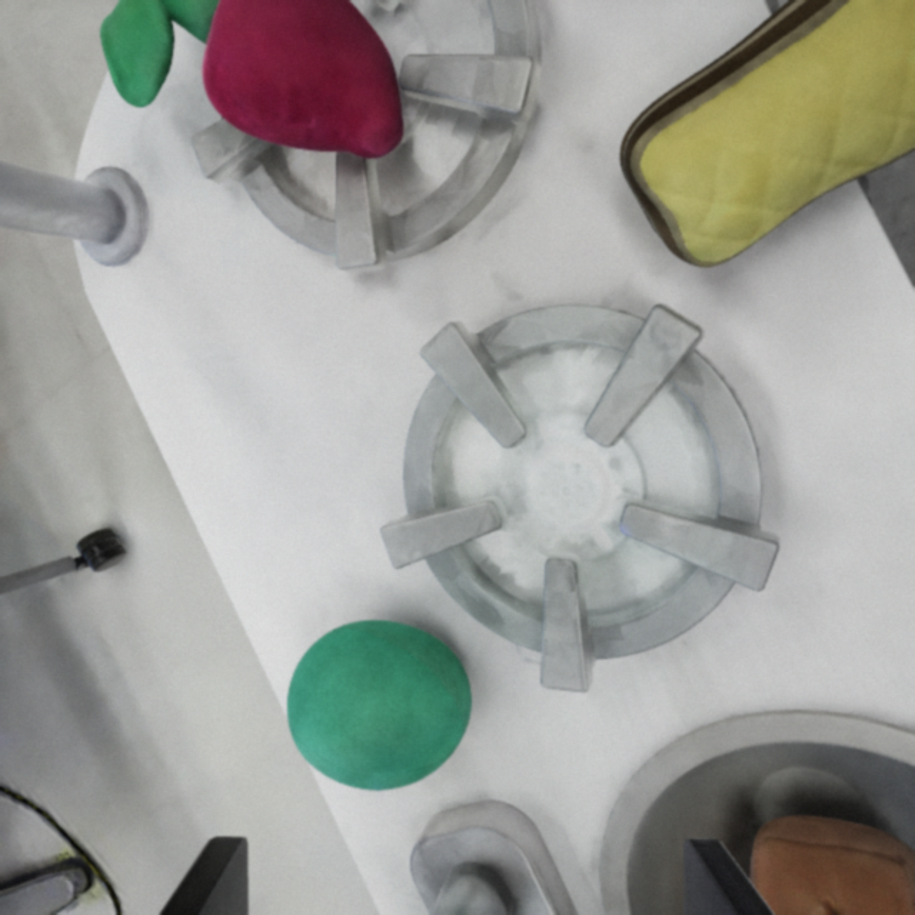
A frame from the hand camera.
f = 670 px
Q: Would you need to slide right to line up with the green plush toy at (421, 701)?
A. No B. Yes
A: A.
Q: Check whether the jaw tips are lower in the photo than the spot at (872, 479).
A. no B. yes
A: B.
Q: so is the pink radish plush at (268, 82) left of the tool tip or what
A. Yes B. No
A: A.
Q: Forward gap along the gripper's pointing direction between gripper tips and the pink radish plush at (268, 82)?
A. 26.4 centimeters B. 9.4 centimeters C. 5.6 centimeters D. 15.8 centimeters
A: C.
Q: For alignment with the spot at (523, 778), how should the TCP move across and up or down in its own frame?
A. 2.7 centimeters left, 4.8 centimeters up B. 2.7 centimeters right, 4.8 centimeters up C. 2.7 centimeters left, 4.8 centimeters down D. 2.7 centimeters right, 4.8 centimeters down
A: D.
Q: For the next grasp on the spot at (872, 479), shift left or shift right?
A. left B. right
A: B.
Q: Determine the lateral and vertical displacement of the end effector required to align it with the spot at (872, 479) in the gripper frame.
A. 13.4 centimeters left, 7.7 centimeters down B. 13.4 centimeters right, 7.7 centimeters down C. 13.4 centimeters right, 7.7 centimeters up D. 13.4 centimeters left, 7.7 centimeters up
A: C.
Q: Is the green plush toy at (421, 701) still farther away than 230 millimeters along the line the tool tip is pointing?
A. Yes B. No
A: B.
